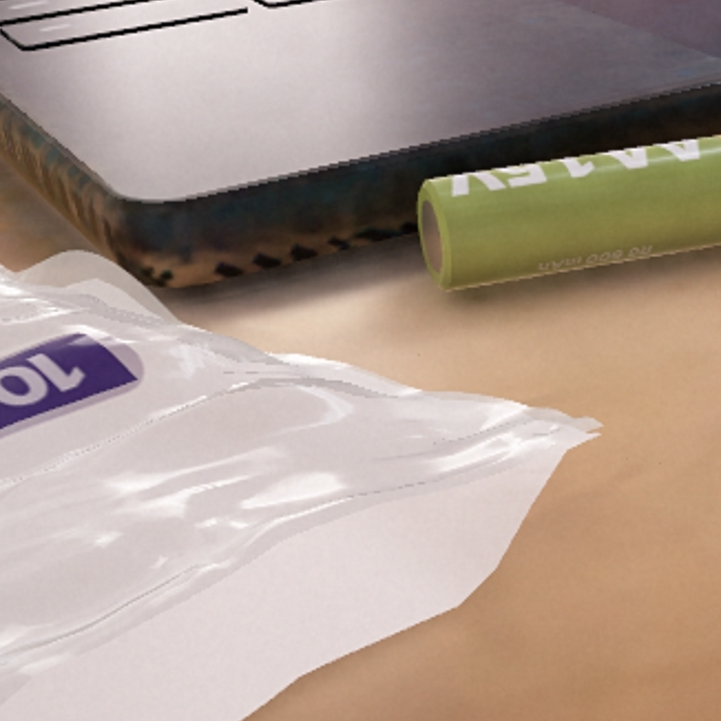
How far does the camera sit from point 447,100? Use cm. No need to be exact. Reply in plain English.
The picture puts point 447,100 at a depth of 25 cm.
Point 719,184 is how far from the camera? Use cm. No need to be exact. Reply in plain English.
The z-distance from the camera to point 719,184 is 22 cm.
Estimate the true distance between point 204,113 and point 394,217. Use cm. No need to be exact. Reply in plain English.
The segment joining point 204,113 and point 394,217 has a length of 4 cm.
